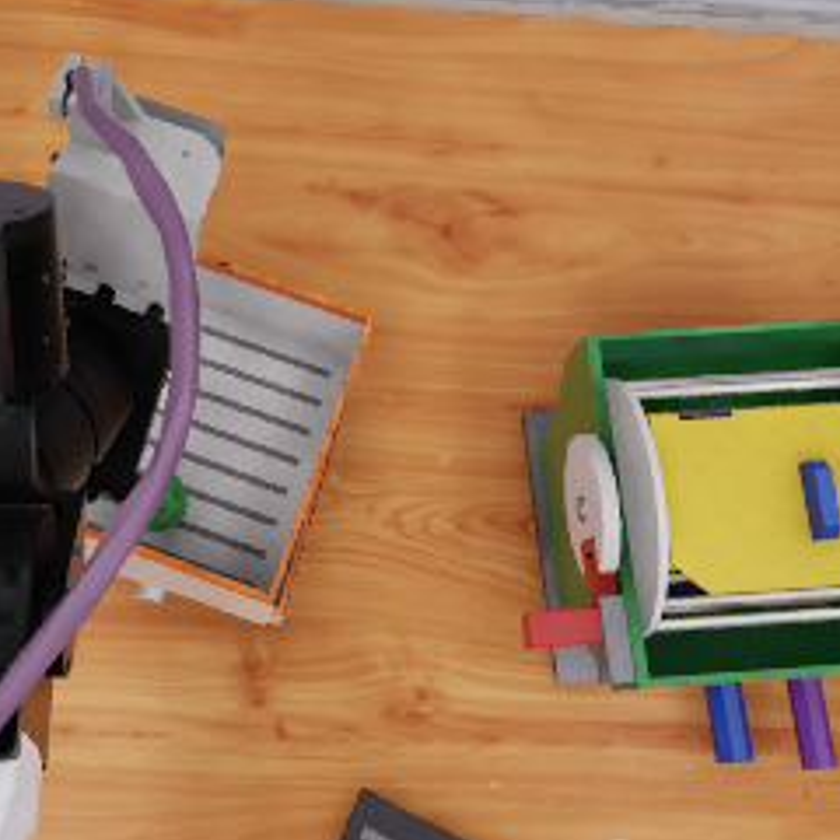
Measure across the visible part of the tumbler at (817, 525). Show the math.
Actual size ≈ 17.1 cm
Edges: (805, 322), (826, 674)
Size in the image = √((826 - 805)² + (674 - 322)²) = 353 px
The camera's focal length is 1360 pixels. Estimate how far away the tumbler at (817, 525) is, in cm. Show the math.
Distance = focal length · actual size / size in the image = 1360 · 17.1 / 353 = 65.9 cm
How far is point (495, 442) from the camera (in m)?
0.79
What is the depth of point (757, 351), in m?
0.71
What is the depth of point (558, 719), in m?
0.74
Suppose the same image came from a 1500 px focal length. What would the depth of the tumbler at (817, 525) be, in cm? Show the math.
Distance = focal length · actual size / size in the image = 1500 · 17.1 / 353 = 72.7 cm
